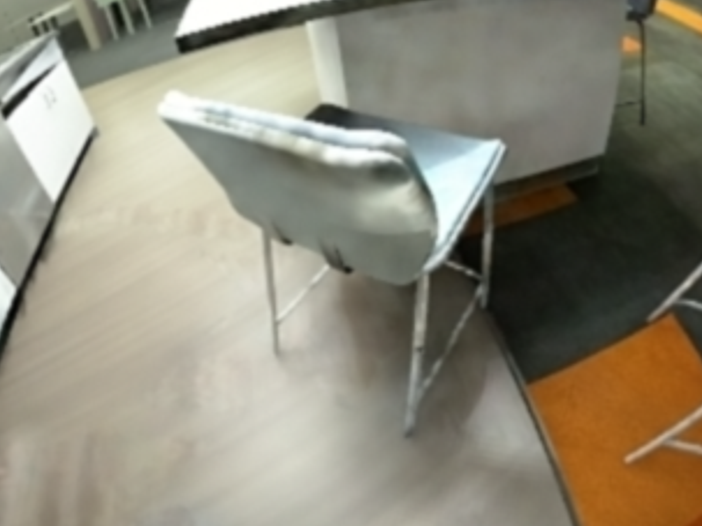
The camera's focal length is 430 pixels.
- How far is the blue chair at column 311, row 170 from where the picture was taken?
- 47.5 cm
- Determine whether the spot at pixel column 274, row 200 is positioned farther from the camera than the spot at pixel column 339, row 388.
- No
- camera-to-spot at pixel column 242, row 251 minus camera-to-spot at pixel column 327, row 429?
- 49.8 cm
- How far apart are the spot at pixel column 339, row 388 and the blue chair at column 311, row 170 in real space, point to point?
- 87.0 cm
